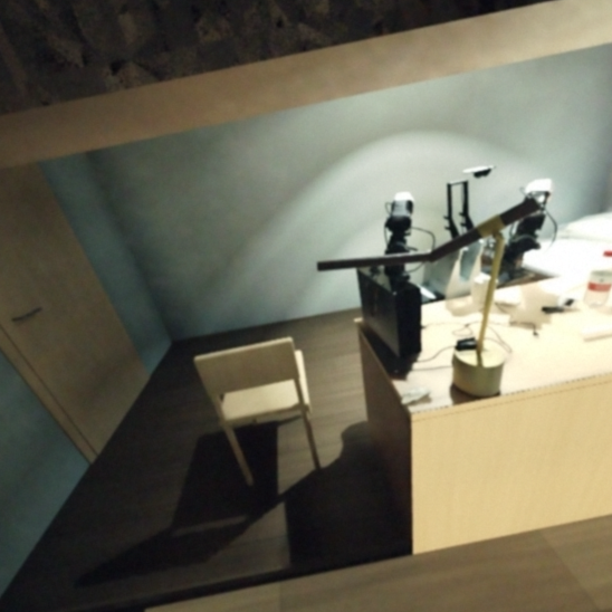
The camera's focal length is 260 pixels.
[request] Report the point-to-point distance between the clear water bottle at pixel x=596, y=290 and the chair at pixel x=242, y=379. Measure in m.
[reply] 1.37
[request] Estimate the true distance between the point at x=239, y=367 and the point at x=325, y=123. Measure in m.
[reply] 2.14
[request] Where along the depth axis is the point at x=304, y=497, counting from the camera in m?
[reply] 1.27
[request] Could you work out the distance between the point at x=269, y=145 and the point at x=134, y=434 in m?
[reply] 2.48
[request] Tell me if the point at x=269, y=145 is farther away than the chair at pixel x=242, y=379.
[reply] Yes
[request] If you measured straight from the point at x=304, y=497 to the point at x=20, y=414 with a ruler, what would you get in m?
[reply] 1.50
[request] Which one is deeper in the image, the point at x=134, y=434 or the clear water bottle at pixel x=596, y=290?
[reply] point at x=134, y=434
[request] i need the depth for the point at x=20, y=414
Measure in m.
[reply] 1.29
